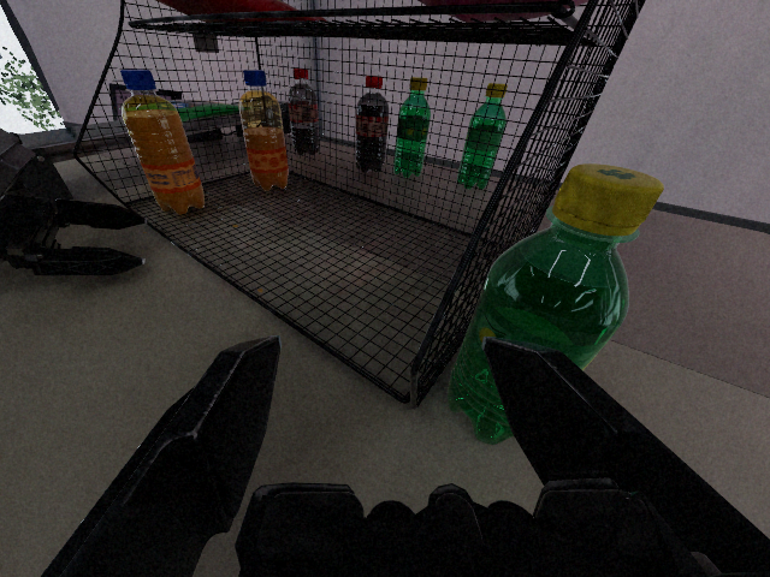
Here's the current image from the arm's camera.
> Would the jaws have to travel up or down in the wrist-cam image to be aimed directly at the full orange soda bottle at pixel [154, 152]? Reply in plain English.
For pointing at the full orange soda bottle at pixel [154, 152], the required shift in the wrist image is up.
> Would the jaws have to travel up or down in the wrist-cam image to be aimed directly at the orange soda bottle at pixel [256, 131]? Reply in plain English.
For pointing at the orange soda bottle at pixel [256, 131], the required shift in the wrist image is up.
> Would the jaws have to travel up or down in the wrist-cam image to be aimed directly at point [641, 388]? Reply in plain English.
For pointing at point [641, 388], the required shift in the wrist image is down.
